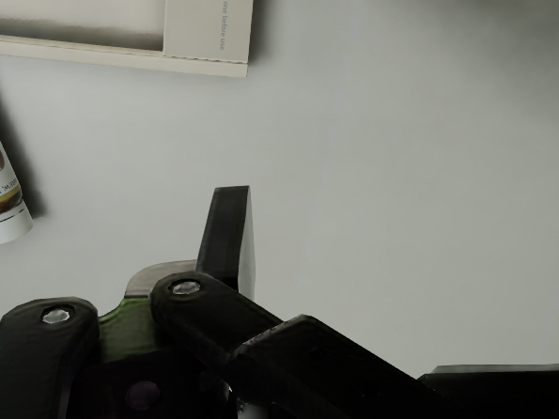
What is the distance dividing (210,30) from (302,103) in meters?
0.063

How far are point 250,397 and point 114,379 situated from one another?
0.024 meters

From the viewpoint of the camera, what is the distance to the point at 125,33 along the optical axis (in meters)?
0.341

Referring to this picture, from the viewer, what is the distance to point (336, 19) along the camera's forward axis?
34.7cm

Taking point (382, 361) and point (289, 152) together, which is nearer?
point (382, 361)

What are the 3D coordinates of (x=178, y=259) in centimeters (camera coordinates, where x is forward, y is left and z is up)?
(38.7, 5.0, -2.5)

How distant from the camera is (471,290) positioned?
407 mm

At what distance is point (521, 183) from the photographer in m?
0.386

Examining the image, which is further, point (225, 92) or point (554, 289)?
point (554, 289)

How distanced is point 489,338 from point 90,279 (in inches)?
8.46

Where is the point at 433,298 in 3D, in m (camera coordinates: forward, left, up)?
(0.407, -0.082, -0.047)

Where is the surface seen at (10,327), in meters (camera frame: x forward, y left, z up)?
(0.110, 0.038, -0.017)

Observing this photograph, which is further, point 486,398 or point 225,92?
point 225,92

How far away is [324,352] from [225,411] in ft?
0.120

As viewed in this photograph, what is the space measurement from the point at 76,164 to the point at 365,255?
0.488ft

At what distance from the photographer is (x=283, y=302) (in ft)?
1.315

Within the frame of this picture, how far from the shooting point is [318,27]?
1.143 feet

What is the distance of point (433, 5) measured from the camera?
0.348m

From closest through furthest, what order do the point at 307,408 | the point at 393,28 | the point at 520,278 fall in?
the point at 307,408, the point at 393,28, the point at 520,278

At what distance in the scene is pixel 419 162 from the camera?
14.85 inches

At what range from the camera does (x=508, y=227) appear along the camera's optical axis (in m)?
0.395

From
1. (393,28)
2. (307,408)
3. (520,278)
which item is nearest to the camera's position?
(307,408)

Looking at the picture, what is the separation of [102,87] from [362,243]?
0.482ft
